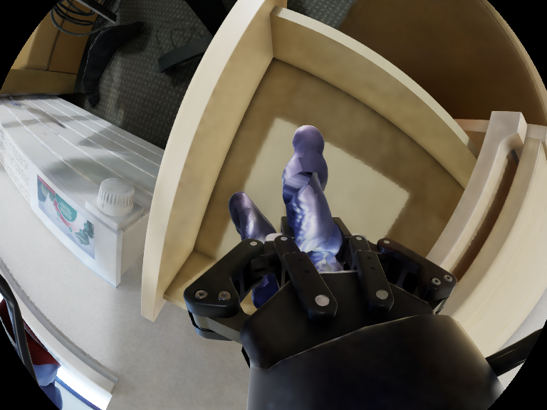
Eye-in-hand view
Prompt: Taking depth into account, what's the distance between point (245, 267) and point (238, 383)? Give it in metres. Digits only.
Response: 0.278

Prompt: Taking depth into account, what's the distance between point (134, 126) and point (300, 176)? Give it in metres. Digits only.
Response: 0.961

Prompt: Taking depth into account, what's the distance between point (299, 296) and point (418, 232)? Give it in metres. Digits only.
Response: 0.324

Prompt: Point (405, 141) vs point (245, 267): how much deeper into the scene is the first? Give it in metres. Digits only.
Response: 0.127

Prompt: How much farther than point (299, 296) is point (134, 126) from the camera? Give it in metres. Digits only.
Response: 0.667

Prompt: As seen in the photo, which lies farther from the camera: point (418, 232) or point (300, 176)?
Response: point (418, 232)

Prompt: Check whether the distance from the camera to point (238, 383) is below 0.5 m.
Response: Yep.

